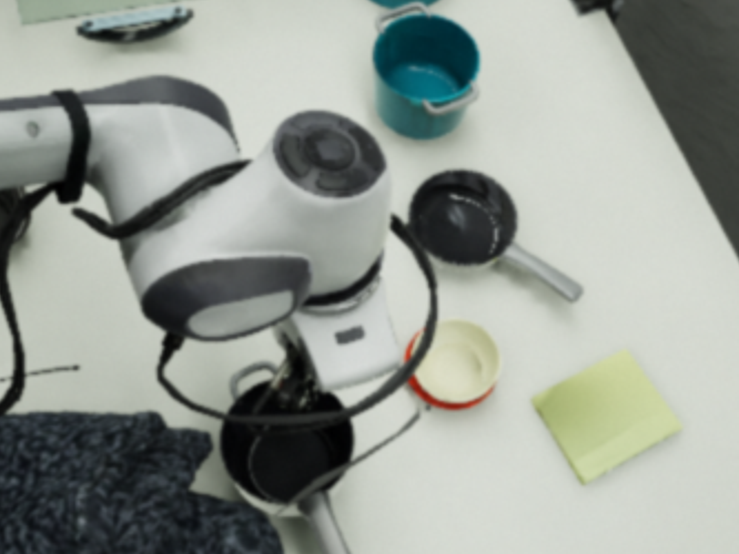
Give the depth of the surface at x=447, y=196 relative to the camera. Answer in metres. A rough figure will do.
The depth of the surface at x=447, y=196 is 1.14 metres.
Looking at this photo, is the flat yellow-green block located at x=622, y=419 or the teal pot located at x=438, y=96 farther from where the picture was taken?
Between the flat yellow-green block located at x=622, y=419 and the teal pot located at x=438, y=96, the more distant from the lens is the teal pot.
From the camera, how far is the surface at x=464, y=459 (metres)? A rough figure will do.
The surface at x=464, y=459 lies at roughly 1.02 metres from the camera.
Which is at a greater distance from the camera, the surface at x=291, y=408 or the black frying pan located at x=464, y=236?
Of the surface at x=291, y=408 and the black frying pan located at x=464, y=236, the camera is farther from the black frying pan located at x=464, y=236.
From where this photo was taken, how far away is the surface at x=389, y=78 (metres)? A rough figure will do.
Relative to the camera, the surface at x=389, y=78 sits at a depth of 1.21 metres.
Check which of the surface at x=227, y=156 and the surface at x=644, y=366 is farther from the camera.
In this photo, of the surface at x=227, y=156 and the surface at x=644, y=366, the more distant one is the surface at x=644, y=366.
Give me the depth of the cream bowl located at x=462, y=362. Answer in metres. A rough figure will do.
The distance between the lens and the cream bowl located at x=462, y=362 is 1.06 metres.
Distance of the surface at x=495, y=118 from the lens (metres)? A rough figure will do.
The surface at x=495, y=118 has a depth from the camera of 1.20 metres.
